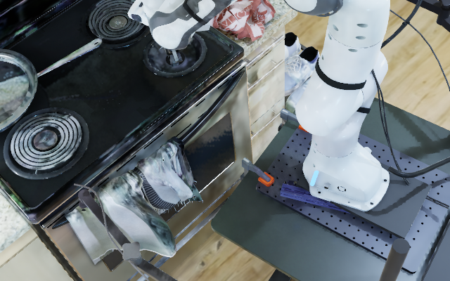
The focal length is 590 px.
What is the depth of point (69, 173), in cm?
151.8
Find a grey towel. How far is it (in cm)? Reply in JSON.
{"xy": [171, 183], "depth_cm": 163.2}
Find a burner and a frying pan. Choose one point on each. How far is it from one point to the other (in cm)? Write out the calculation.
Burner: at (42, 141), depth ≈ 156.5 cm
Frying pan: at (97, 43), depth ≈ 160.9 cm
Offset in the image plane ≈ 29.9 cm
Depth offset = 160.9 - 156.5 = 4.4 cm
Distance = sqrt(offset in the image plane^2 + depth offset^2) = sqrt(29.9^2 + 4.4^2) = 30.2 cm
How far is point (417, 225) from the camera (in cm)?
149.2
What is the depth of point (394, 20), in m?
2.974
